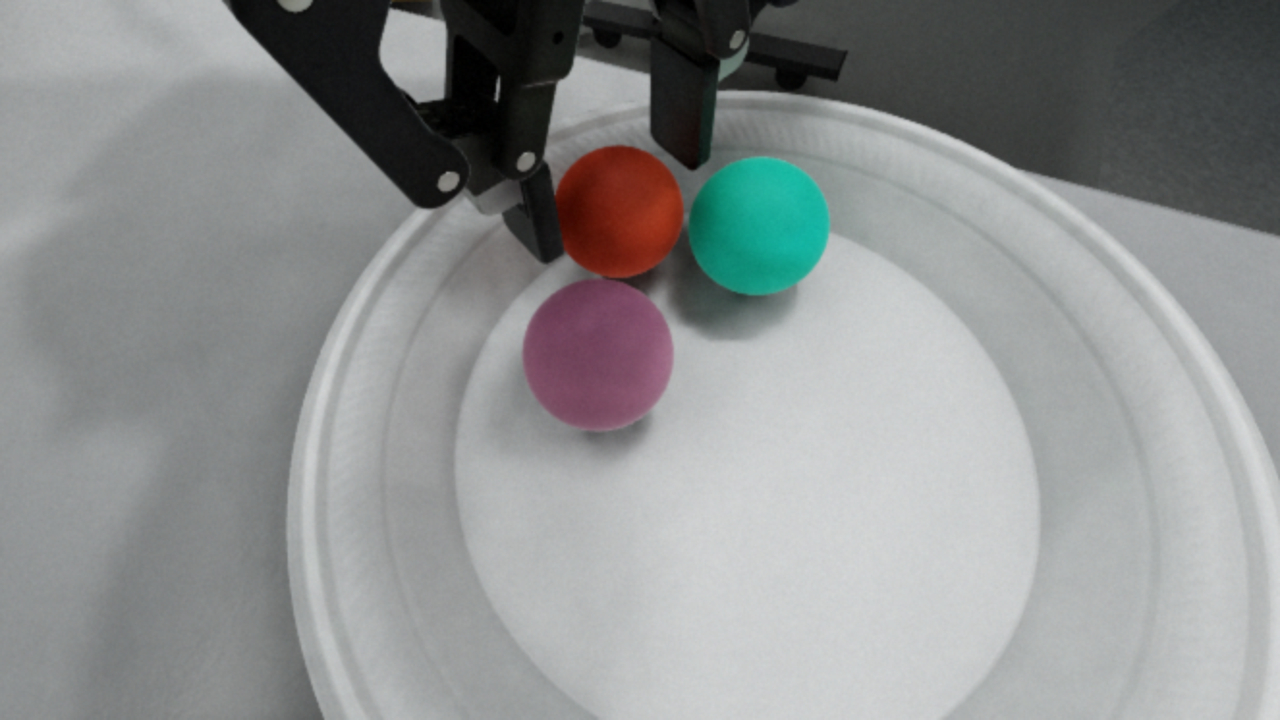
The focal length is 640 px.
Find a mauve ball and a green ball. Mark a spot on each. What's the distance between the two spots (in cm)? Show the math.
Mauve ball: at (626, 367), depth ~ 15.0 cm
Green ball: at (748, 205), depth ~ 17.0 cm
Difference across the image ~ 5.3 cm
Depth difference = 17.0 - 15.0 = 2.0 cm
Distance = sqrt(difference across the image**2 + depth difference**2) = sqrt(5.3**2 + 2.0**2) = 5.7 cm
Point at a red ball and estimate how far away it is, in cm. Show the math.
Position in the image: (609, 190)
Edges: (609, 146), (632, 275)
Span in pixels = sqrt((632 - 609)**2 + (275 - 146)**2) = 131 px
Actual span ~ 3.8 cm
Distance = focal length * actual span / span in pixels = 640 * 3.8 / 131 = 18.6 cm
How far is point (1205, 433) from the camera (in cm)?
14.3
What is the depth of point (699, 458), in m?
0.172
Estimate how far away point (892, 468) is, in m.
0.166
